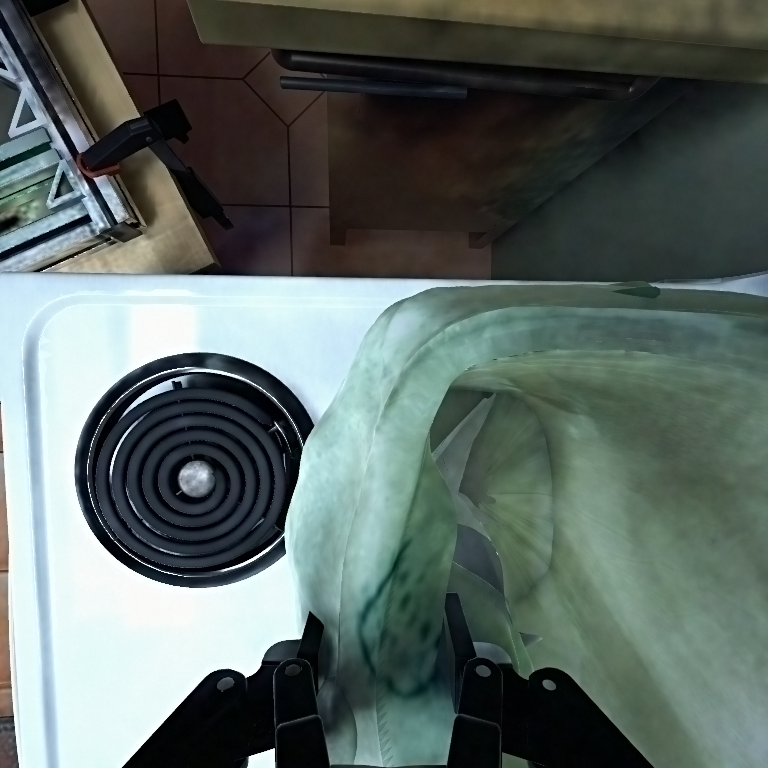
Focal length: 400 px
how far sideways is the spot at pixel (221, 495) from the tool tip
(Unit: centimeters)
12.9 left
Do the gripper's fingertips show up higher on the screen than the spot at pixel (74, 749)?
yes
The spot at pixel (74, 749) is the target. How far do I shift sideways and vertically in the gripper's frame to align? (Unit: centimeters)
25.5 left; 20.9 down
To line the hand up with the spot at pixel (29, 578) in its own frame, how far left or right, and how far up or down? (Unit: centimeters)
27.7 left; 6.0 down
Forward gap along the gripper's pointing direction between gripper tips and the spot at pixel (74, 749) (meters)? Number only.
0.141
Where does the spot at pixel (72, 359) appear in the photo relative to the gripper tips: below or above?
above
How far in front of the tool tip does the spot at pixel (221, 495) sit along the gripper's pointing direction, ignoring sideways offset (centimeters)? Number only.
14.1
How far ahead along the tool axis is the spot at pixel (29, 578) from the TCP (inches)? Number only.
5.3
